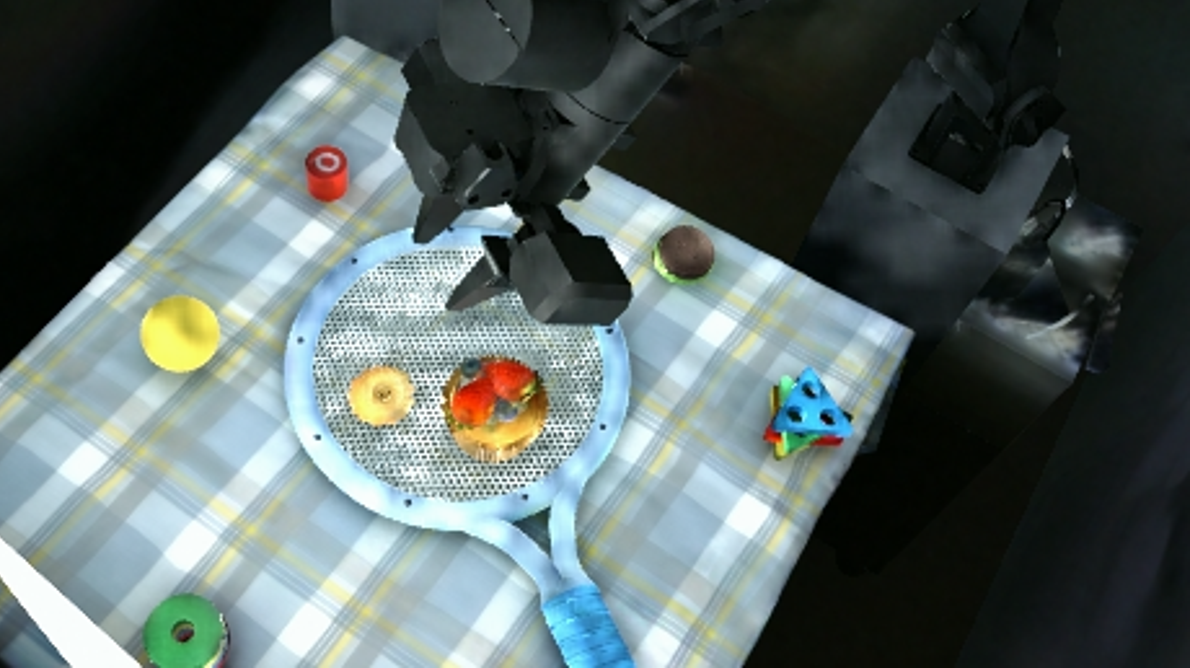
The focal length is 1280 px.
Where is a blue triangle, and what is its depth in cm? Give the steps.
Pixel: (813, 410)
Opposite edges: (788, 396), (851, 433)
Size in the image = sqrt((851 - 788)^2 + (433 - 396)^2) = 73 px
Actual size ≈ 4.7 cm
Distance = focal length * actual size / size in the image = 1280 * 4.7 / 73 = 82.4 cm
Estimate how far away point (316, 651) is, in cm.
75.9
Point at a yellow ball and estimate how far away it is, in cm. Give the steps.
Pixel: (187, 330)
Opposite edges: (145, 350), (214, 316)
Size in the image = sqrt((214 - 145)^2 + (350 - 316)^2) = 77 px
Actual size ≈ 4.8 cm
Distance = focal length * actual size / size in the image = 1280 * 4.8 / 77 = 79.8 cm
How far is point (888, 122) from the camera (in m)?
1.02
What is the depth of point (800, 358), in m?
0.90
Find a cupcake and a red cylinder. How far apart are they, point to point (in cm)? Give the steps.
Cupcake: at (492, 387), depth ≈ 78.0 cm
Red cylinder: at (327, 182), depth ≈ 90.4 cm
Gap across the image ≈ 18.2 cm
Depth gap = 90.4 - 78.0 = 12.4 cm
Distance = sqrt(gap across the image^2 + depth gap^2) = sqrt(18.2^2 + 12.4^2) = 22.0 cm
